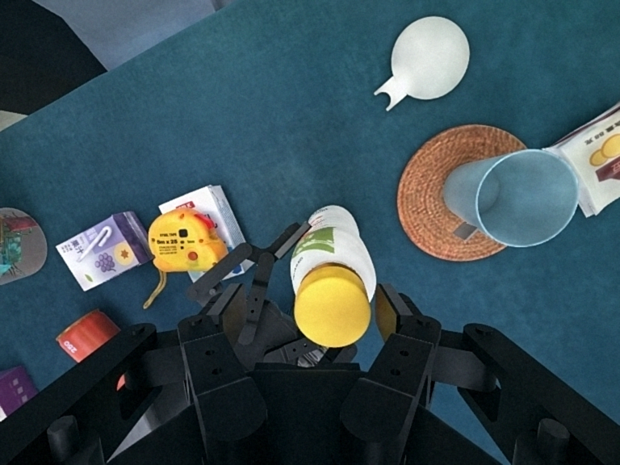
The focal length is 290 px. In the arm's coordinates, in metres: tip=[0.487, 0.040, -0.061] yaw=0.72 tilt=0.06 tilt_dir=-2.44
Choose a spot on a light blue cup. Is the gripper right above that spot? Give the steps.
Light blue cup: at (508, 184)
Going straight down, the gripper lands at: (313, 283)
Offset right in the image ≈ 0.197 m
Offset up in the image ≈ 0.052 m
Image right, in the arm's axes = (cos(yaw), sin(yaw)) = (cos(0.72), sin(0.72)) = (0.752, 0.659)
Image up, in the arm's axes = (-sin(yaw), cos(yaw)) = (-0.659, 0.752)
Move = offset right × image right + offset up × image up = 0.197 × (0.752, 0.659) + 0.052 × (-0.659, 0.752) = (0.114, 0.169) m
New position = tip + move = (0.487, 0.040) + (0.114, 0.169) = (0.601, 0.209) m
Distance to move = √(0.114² + 0.169²) = 0.204 m
Lined up (within 0.02 m)? 0.204 ≥ 0.02, so no
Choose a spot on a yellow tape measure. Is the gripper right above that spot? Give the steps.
Yellow tape measure: at (184, 241)
Going straight down, the gripper lands at: (313, 283)
Offset right in the image ≈ -0.140 m
Offset up in the image ≈ -0.001 m
Image right, in the arm's axes = (cos(yaw), sin(yaw)) = (cos(0.72), sin(0.72)) = (0.752, 0.659)
Image up, in the arm's axes = (-sin(yaw), cos(yaw)) = (-0.659, 0.752)
Move = offset right × image right + offset up × image up = -0.140 × (0.752, 0.659) + (-0.001) × (-0.659, 0.752) = (-0.105, -0.093) m
New position = tip + move = (0.487, 0.040) + (-0.105, -0.093) = (0.382, -0.053) m
Distance to move = √((-0.105)² + (-0.093)²) = 0.140 m
Lined up (within 0.02 m)? 0.140 ≥ 0.02, so no
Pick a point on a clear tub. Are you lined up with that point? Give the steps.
Clear tub: at (20, 246)
Going straight down, the gripper lands at: (313, 283)
Offset right in the image ≈ -0.372 m
Offset up in the image ≈ -0.019 m, ignoring height (the point only appears above the landing spot because of the viewpoint)
Image right, in the arm's axes = (cos(yaw), sin(yaw)) = (cos(0.72), sin(0.72)) = (0.752, 0.659)
Image up, in the arm's axes = (-sin(yaw), cos(yaw)) = (-0.659, 0.752)
Move = offset right × image right + offset up × image up = -0.372 × (0.752, 0.659) + (-0.019) × (-0.659, 0.752) = (-0.267, -0.259) m
New position = tip + move = (0.487, 0.040) + (-0.267, -0.259) = (0.220, -0.219) m
Distance to move = √((-0.267)² + (-0.259)²) = 0.372 m
Lined up (within 0.02 m)? 0.372 ≥ 0.02, so no
